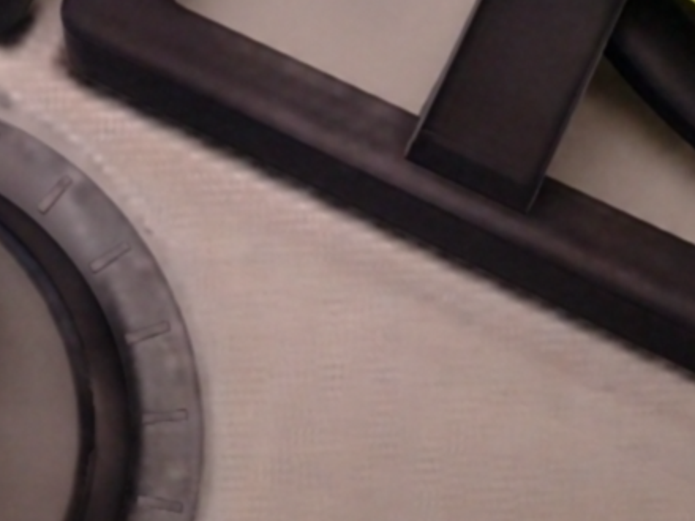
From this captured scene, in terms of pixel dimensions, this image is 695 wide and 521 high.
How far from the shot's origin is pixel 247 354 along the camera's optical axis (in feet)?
0.51

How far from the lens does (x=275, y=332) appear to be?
0.506 ft

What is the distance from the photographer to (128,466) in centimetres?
14.9

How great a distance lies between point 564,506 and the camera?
6.04 inches

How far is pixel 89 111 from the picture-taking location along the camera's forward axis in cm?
15.6

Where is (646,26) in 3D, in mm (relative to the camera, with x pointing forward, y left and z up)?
(144, -23, 18)

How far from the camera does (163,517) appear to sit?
150 millimetres

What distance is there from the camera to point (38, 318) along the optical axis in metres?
0.14

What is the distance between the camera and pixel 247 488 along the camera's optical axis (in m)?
0.15

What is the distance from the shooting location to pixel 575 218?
0.479 feet

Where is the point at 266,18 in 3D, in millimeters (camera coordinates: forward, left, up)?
(157, 7, 21)
